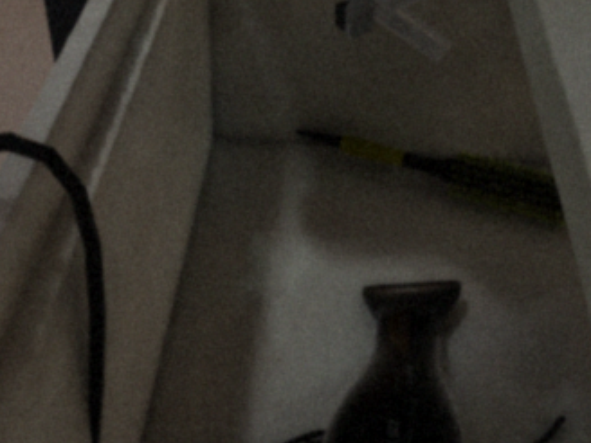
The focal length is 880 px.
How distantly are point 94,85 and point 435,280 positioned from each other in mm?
326

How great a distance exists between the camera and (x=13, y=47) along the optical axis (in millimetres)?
2050

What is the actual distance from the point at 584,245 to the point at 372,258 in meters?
0.380

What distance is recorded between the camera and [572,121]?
33.4cm

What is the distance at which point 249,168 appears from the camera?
2.511ft

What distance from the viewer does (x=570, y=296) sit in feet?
2.170

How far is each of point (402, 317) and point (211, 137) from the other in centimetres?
29.2

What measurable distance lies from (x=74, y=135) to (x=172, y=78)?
16.7 cm

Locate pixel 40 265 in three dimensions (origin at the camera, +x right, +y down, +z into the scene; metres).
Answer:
(-0.105, 0.018, 0.366)

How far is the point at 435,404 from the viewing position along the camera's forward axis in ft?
1.598

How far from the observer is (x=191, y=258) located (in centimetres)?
67.9

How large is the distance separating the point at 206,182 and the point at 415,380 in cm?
31.1

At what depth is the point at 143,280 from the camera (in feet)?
1.728

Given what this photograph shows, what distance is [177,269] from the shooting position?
651mm

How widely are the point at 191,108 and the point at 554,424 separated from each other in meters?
0.342

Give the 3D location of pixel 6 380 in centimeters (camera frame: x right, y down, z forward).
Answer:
(-10.5, 5.8, 32.1)

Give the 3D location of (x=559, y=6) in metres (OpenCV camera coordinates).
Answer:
(0.122, -0.099, 0.402)

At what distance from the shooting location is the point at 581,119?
13.12 inches
